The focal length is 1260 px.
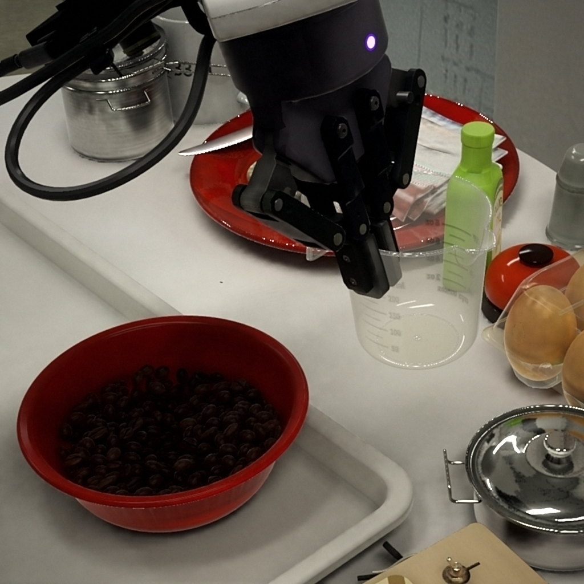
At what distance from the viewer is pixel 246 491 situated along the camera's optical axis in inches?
26.76

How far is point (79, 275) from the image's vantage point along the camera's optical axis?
0.895 meters

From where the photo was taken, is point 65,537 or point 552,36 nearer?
point 65,537

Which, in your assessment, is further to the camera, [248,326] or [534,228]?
[534,228]

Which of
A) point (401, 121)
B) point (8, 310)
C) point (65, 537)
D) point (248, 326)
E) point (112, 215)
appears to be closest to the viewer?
point (401, 121)

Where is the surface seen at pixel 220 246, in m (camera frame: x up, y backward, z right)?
(0.034, -0.942, -0.054)

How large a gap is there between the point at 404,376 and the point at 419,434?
0.056 m

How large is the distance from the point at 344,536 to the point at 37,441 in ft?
0.585

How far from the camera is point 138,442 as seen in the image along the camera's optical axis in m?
0.725

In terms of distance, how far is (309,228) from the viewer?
22.86 inches

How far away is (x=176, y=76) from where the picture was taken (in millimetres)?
1082

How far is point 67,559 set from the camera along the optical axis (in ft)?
2.251

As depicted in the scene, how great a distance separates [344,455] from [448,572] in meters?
0.108

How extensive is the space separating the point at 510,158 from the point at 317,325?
234 mm

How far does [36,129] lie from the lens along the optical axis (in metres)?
1.117

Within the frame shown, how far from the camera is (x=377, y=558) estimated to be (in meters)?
0.680

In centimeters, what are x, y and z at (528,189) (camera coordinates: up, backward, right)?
(8.0, -98.3, 18.5)
